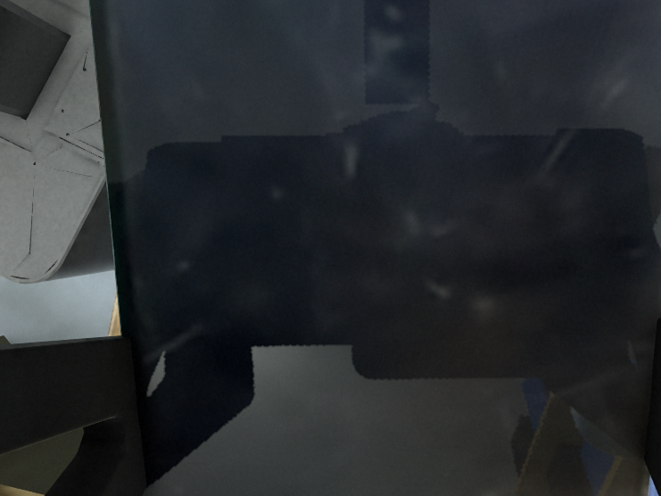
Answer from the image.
> How far off is the spot at <436, 442> from whoever took this picture?
A) 36 millimeters
B) 72 millimeters
B
> I want the one farther from the camera, the spot at <647, 201> or the spot at <103, 235>.
A) the spot at <647, 201>
B) the spot at <103, 235>
B
> How far does the spot at <351, 70> lie from the point of view of this shot?
A) 61 millimeters
B) 117 millimeters
C) 226 millimeters
A
> At what distance from the camera does the spot at <216, 381> appear?
A) 24 millimeters
B) 75 millimeters
C) 42 millimeters
B
> Give me the range from the camera to the spot at <123, 235>.
A) 71 millimeters
B) 34 millimeters
C) 149 millimeters
A
> Quick one: depth of the spot at <458, 321>?
A) 168 millimeters
B) 67 millimeters
C) 106 millimeters
B
